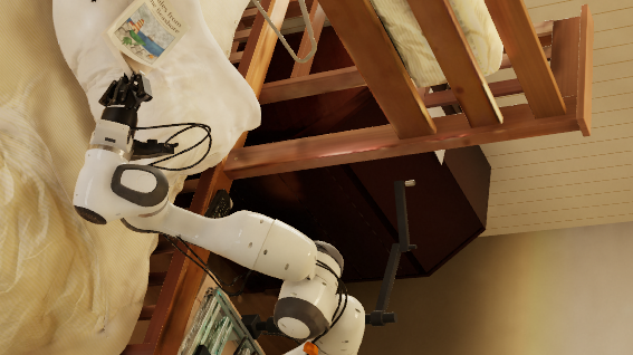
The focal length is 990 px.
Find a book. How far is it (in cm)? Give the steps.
Position in the image: (152, 38)
Edges: (123, 11), (167, 54)
Span in the image = sqrt((167 - 123)^2 + (54 - 11)^2) = 62 px
Physical span: about 12.7 cm
Distance from the camera = focal length * physical span / span in the image = 990 * 12.7 / 62 = 202.8 cm
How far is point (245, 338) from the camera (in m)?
2.50
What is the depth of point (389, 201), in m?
3.53
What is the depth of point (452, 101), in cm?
233.3
